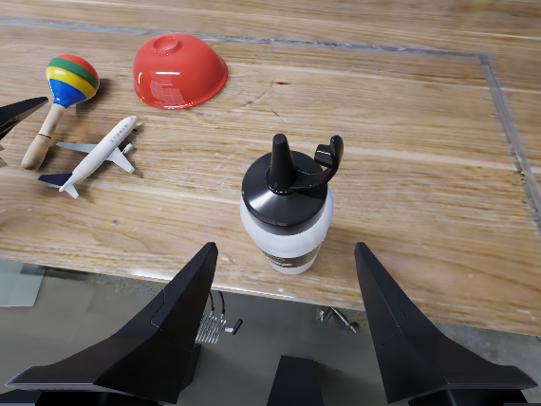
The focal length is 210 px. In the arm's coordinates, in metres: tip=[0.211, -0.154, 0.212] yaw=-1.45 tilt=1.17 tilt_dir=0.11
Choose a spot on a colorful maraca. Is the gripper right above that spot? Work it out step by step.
Colorful maraca: at (68, 80)
Going straight down, the gripper lands at: (291, 272)
Error right in the picture ~ -0.340 m
Error up in the picture ~ 0.276 m
Picture right, in the arm's axes = (cos(yaw), sin(yaw)) = (cos(-1.45), sin(-1.45)) = (0.121, -0.993)
Picture up, in the arm's axes = (-sin(yaw), cos(yaw)) = (0.993, 0.121)
Move = error right * picture right + error up * picture up = -0.340 * (0.121, -0.993) + 0.276 * (0.993, 0.121) = (0.233, 0.371) m
Target = tip + move = (0.211, -0.154) + (0.233, 0.371) = (0.444, 0.217) m
Length of the move = sqrt(0.233**2 + 0.371**2) = 0.438 m
Lined up (within 0.02 m)? 0.438 >= 0.02, so no
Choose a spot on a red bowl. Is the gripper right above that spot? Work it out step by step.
Red bowl: at (185, 82)
Going straight down, the gripper lands at: (291, 272)
Error right in the picture ~ -0.170 m
Error up in the picture ~ 0.286 m
Picture right, in the arm's axes = (cos(yaw), sin(yaw)) = (cos(-1.45), sin(-1.45)) = (0.121, -0.993)
Picture up, in the arm's axes = (-sin(yaw), cos(yaw)) = (0.993, 0.121)
Move = error right * picture right + error up * picture up = -0.170 * (0.121, -0.993) + 0.286 * (0.993, 0.121) = (0.263, 0.203) m
Target = tip + move = (0.211, -0.154) + (0.263, 0.203) = (0.474, 0.049) m
Length of the move = sqrt(0.263**2 + 0.203**2) = 0.332 m
Lined up (within 0.02 m)? 0.332 >= 0.02, so no
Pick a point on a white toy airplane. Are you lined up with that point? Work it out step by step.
White toy airplane: at (115, 136)
Going straight down, the gripper lands at: (291, 272)
Error right in the picture ~ -0.256 m
Error up in the picture ~ 0.187 m
Picture right, in the arm's axes = (cos(yaw), sin(yaw)) = (cos(-1.45), sin(-1.45)) = (0.121, -0.993)
Picture up, in the arm's axes = (-sin(yaw), cos(yaw)) = (0.993, 0.121)
Move = error right * picture right + error up * picture up = -0.256 * (0.121, -0.993) + 0.187 * (0.993, 0.121) = (0.155, 0.277) m
Target = tip + move = (0.211, -0.154) + (0.155, 0.277) = (0.366, 0.123) m
Length of the move = sqrt(0.155**2 + 0.277**2) = 0.317 m
Lined up (within 0.02 m)? 0.317 >= 0.02, so no
